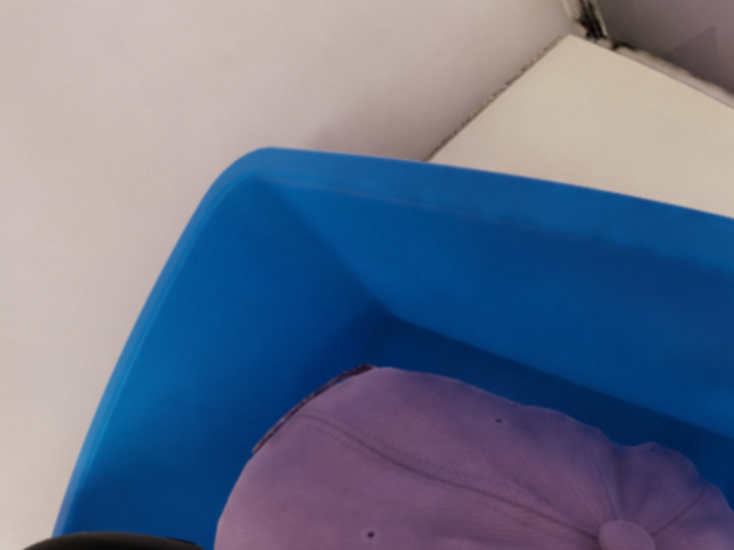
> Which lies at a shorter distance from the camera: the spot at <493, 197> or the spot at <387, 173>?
the spot at <493, 197>
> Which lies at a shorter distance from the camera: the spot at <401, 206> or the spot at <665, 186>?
the spot at <401, 206>
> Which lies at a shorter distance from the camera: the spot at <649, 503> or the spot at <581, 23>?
the spot at <649, 503>
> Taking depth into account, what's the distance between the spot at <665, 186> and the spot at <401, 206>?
16.8 centimeters
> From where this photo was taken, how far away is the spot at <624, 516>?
10.6 centimeters
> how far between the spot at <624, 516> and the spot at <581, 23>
39.1 centimeters
